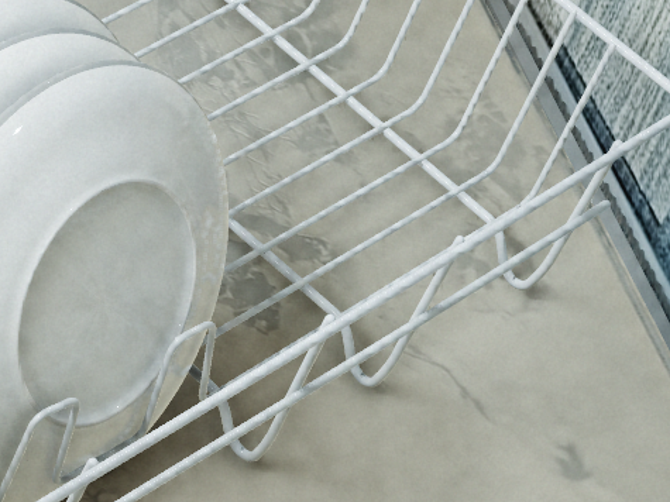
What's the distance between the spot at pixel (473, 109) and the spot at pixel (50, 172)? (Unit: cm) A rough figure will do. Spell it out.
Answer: thirty-three centimetres
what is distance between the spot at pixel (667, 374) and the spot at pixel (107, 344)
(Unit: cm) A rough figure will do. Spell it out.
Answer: thirty-one centimetres
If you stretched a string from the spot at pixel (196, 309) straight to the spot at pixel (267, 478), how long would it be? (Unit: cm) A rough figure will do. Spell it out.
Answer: nine centimetres
